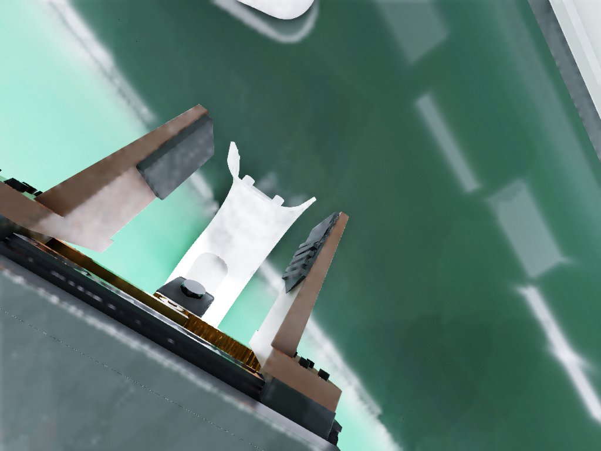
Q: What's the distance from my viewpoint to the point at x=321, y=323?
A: 167 millimeters
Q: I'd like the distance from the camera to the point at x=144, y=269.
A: 159 millimeters
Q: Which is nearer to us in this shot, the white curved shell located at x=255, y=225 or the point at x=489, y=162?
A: the white curved shell located at x=255, y=225
